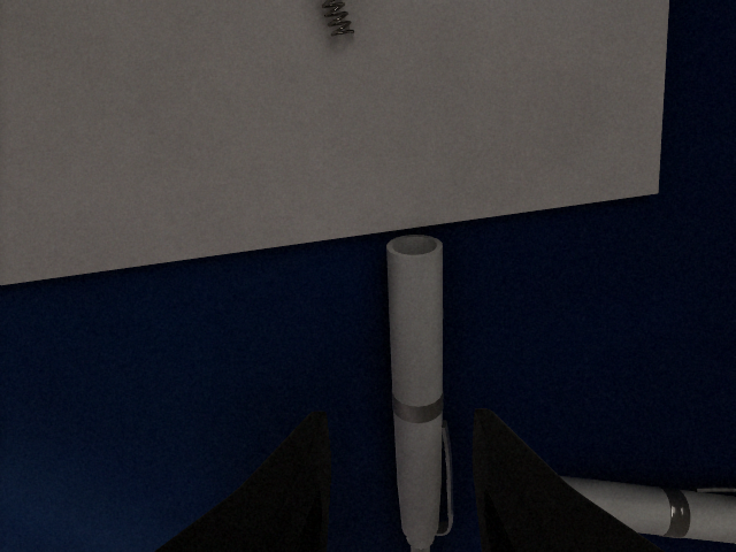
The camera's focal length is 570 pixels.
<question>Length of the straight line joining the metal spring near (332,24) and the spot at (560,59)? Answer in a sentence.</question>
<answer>The segment joining the metal spring near (332,24) and the spot at (560,59) has a length of 4.1 cm.</answer>
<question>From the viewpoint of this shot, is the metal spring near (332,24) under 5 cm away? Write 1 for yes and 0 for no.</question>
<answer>0</answer>
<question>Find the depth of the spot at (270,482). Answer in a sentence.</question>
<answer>From the viewpoint of this photo, the spot at (270,482) is 7.8 cm away.</answer>
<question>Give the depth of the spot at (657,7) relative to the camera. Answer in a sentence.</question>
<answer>The estimated depth of the spot at (657,7) from the camera is 9.7 cm.</answer>
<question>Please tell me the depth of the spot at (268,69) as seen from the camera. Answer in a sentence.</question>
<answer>The z-distance from the camera to the spot at (268,69) is 10.5 cm.</answer>
